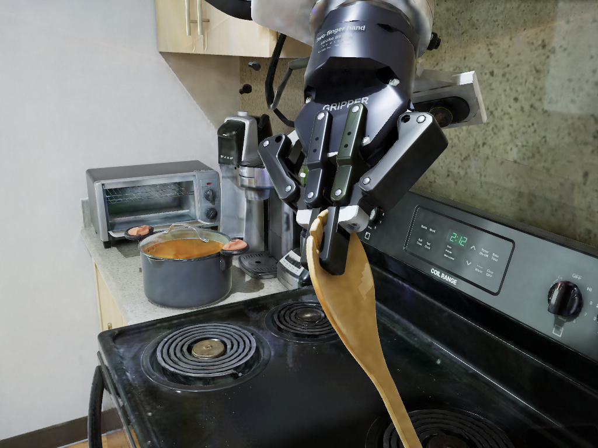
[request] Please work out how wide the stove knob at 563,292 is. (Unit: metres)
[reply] 0.05
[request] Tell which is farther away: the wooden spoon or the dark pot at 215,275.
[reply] dark pot
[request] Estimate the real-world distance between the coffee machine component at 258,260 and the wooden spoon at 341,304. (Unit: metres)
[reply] 1.24
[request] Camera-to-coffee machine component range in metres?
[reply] 1.56
